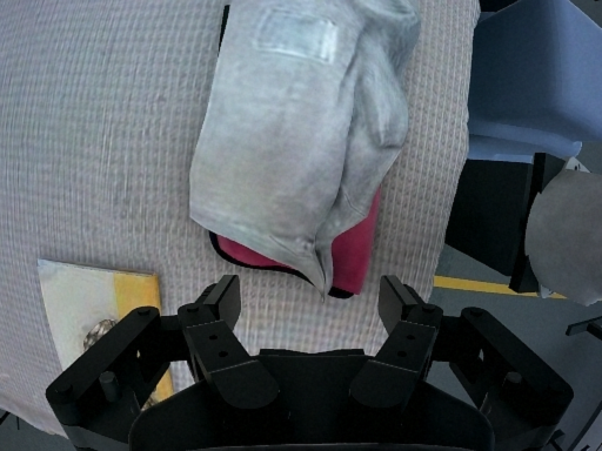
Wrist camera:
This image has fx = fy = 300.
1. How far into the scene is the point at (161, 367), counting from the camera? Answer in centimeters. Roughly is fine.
Seen from the camera, the point at (161, 367) lies at a depth of 10 cm.
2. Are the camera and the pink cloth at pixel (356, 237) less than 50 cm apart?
yes
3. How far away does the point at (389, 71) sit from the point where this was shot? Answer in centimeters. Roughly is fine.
From the viewpoint of this photo, the point at (389, 71) is 20 cm away.
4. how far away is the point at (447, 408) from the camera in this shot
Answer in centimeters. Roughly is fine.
In camera coordinates, the point at (447, 408) has a depth of 6 cm.
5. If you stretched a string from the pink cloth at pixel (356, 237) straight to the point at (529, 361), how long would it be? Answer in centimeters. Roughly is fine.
Taking depth into account, the pink cloth at pixel (356, 237) and the point at (529, 361) are 18 cm apart.
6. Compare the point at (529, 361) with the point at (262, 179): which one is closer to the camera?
Depth-wise, of the point at (529, 361) and the point at (262, 179), the nearer is the point at (529, 361).
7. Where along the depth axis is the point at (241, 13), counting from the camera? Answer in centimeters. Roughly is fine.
The camera depth at the point at (241, 13) is 18 cm.
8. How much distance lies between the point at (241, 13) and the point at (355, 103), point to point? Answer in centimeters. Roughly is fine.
The distance separating the point at (241, 13) and the point at (355, 103) is roughly 11 cm.
